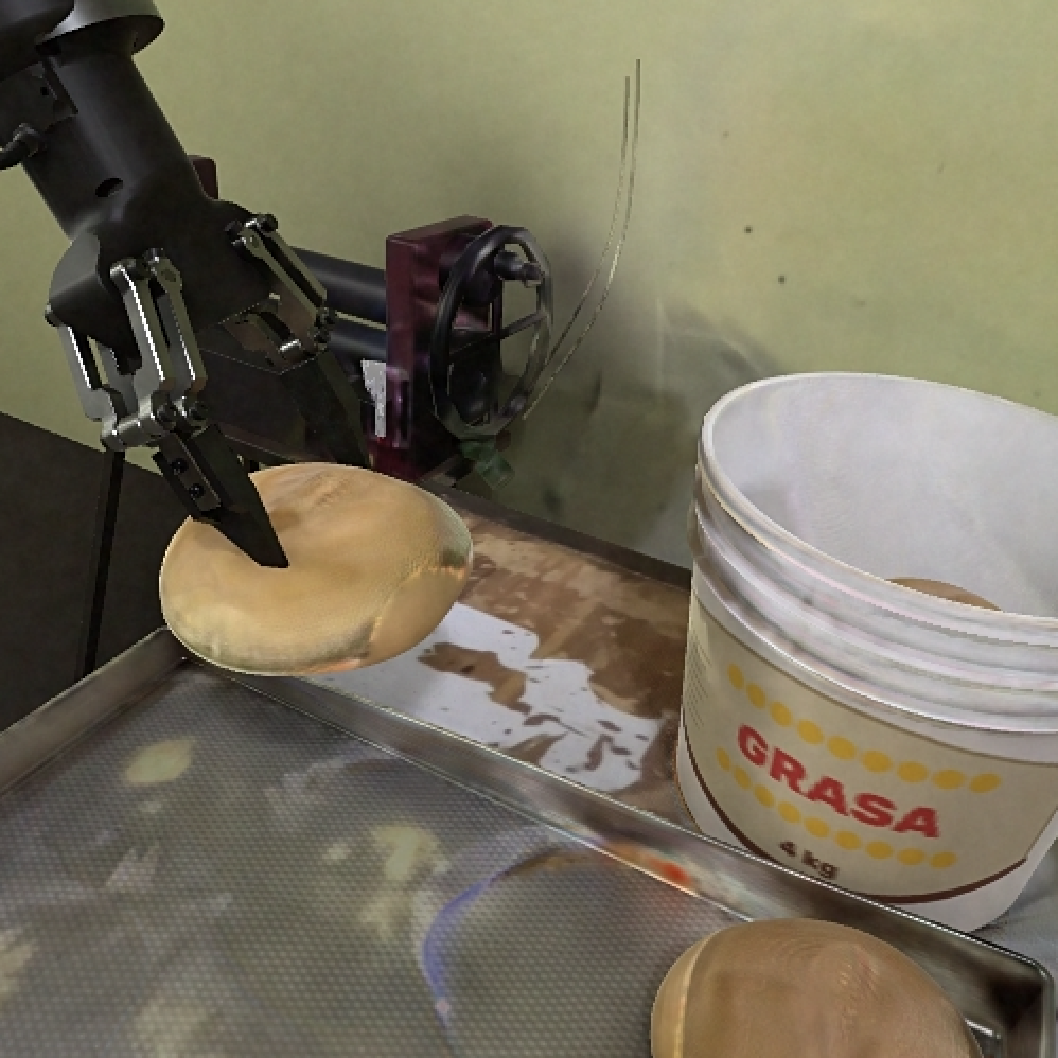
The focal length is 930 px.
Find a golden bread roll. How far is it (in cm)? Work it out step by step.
Position in the image: (410, 577)
Opposite edges: (161, 569), (472, 569)
Size in pixels = 472 - 161 = 311 px
Physical size ~ 11.8 cm
Depth = focal length * physical size / size in pixels = 930 * 11.8 / 311 = 35.3 cm
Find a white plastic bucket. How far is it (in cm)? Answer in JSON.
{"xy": [957, 751], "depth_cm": 33.7}
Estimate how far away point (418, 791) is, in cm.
45.4
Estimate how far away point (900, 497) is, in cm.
50.4
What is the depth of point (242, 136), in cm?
199.5
